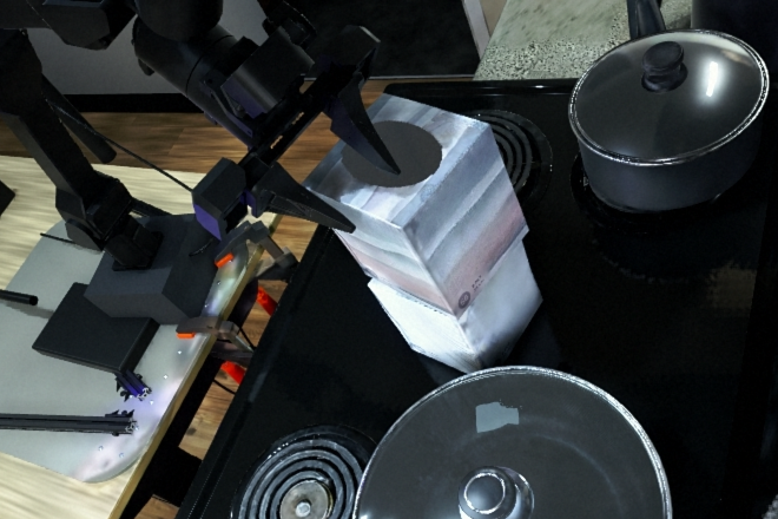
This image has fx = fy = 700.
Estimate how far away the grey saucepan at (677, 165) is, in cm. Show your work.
Physical span ≈ 16.9 cm
Edges: (589, 180), (757, 152)
Apparent span = √((757 − 589)² + (180 − 152)²) = 170 px
Distance = focal length × physical span ÷ apparent span = 700 × 16.9 ÷ 170 = 69.6 cm
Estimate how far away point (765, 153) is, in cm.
76.5
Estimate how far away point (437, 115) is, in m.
0.561
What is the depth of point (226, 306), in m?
1.041
